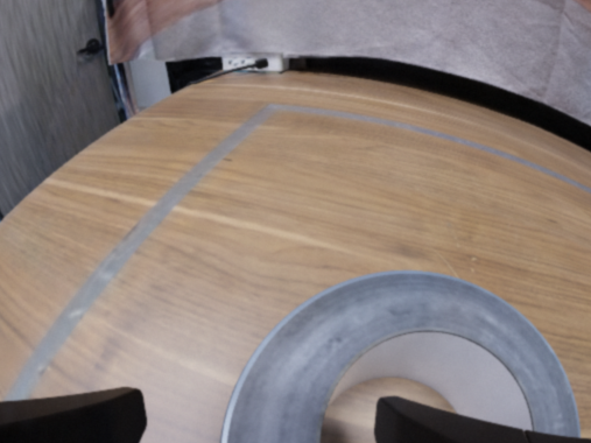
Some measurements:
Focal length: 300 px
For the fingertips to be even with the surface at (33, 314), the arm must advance 96 mm.
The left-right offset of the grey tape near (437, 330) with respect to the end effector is 63 mm right.
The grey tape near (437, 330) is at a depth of 100 mm.
